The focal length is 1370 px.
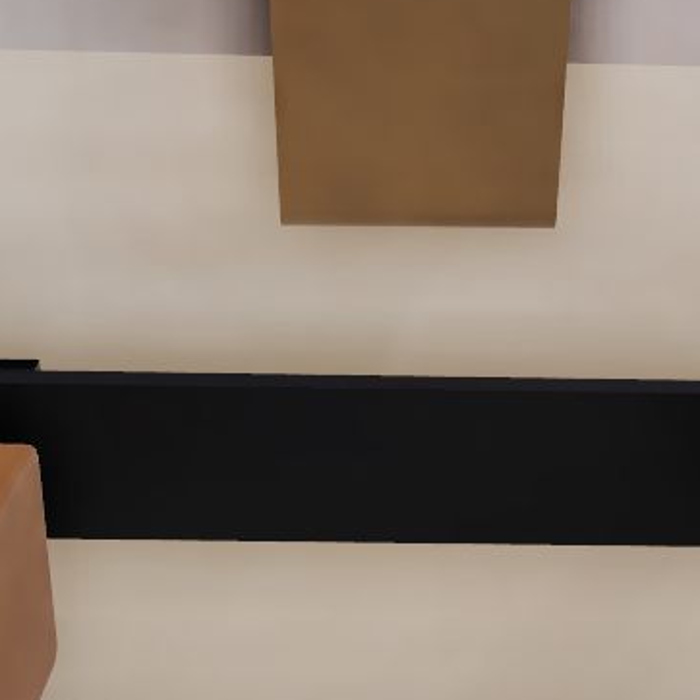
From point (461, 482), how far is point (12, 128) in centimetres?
3.0

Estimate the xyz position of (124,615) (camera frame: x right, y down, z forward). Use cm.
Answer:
(-1.4, 1.6, 8.7)

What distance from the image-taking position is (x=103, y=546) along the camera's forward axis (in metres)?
0.08

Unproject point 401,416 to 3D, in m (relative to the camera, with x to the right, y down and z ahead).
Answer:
(0.003, 0.003, 0.069)

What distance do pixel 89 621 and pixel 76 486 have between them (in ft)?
0.06

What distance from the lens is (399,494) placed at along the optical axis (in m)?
0.07

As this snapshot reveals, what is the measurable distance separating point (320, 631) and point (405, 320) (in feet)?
0.07

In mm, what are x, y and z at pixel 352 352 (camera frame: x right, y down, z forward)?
(0, 0, 77)

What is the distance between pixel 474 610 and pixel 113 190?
34 millimetres

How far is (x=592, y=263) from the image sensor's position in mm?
74

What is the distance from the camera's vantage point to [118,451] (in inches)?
2.79

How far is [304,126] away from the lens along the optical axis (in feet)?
0.20

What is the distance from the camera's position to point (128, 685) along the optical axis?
89mm

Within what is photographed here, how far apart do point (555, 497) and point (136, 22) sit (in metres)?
0.03

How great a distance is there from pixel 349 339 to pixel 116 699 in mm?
30

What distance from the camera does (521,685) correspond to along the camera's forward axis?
0.09 meters

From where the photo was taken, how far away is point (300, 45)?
6.0 cm

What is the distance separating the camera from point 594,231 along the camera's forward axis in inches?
2.88
